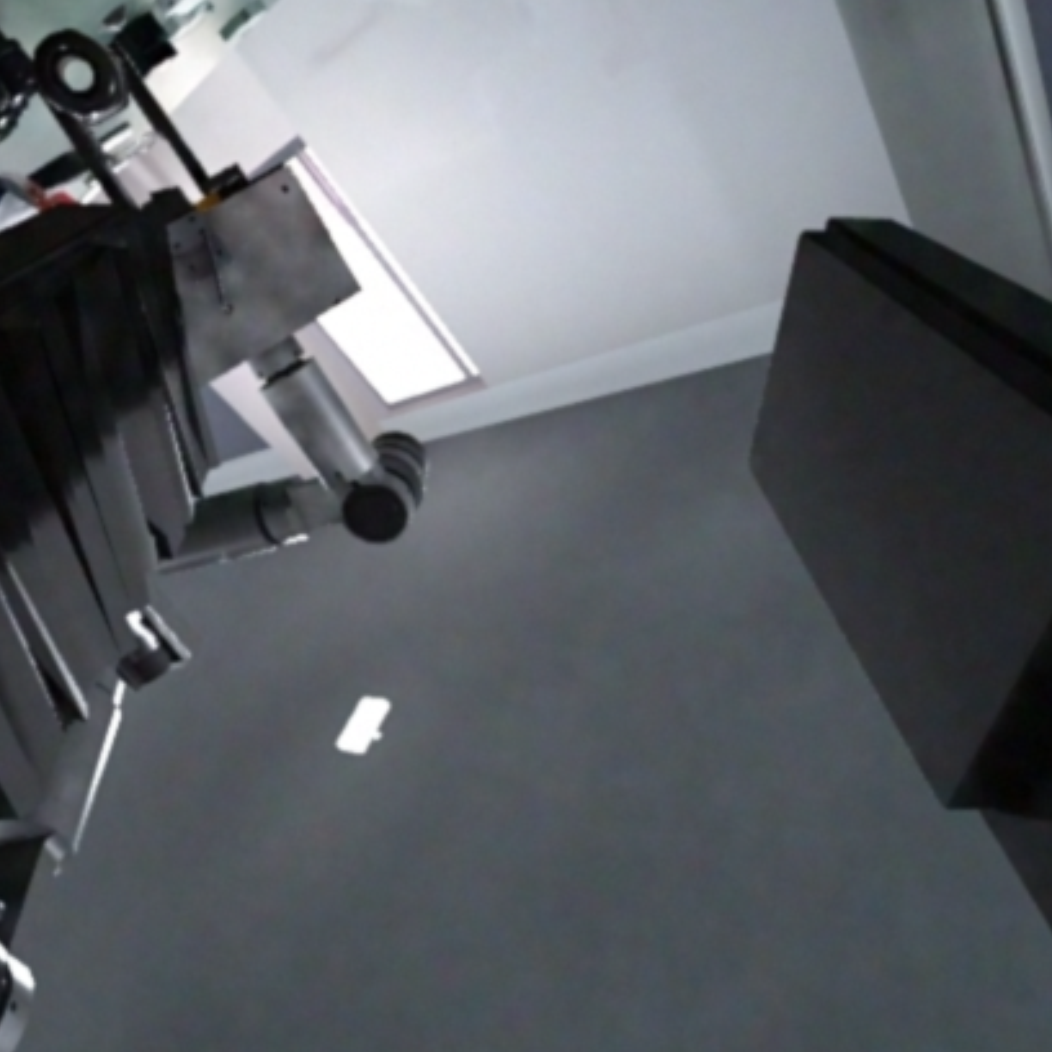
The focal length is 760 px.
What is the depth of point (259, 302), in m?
0.46
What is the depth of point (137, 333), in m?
0.07
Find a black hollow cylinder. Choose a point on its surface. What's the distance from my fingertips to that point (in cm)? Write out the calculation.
Where the fingertips would meet: at (487, 351), depth ≈ 8.0 cm
Black hollow cylinder: at (104, 101), depth ≈ 39.0 cm
Forward = object depth - fingertip depth = 39.0 - 8.0 = 31.0 cm
Right of the fingertips ≈ -21.0 cm
Down from the fingertips ≈ -18.8 cm
Total distance = √(forward² + right² + down²) = √(31.0² + (-21.0)² + (-18.8)²) = 41.9 cm
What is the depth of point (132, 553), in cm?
6.4
